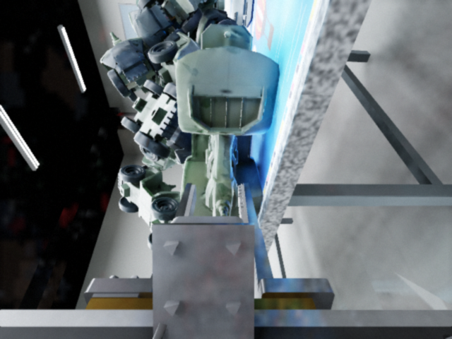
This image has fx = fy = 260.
To be level with the spot at pixel (x=167, y=195), the gripper must still advance 20 cm.
Lining up the fingers on the spot at pixel (x=109, y=63) means moving them 17 cm to the left and 7 cm up.
As far as I can tell, the spot at pixel (x=109, y=63) is 39 cm from the camera.
In the end effector frame, the vertical misalignment between the approach axis and the spot at pixel (x=167, y=195) is 13 cm down.
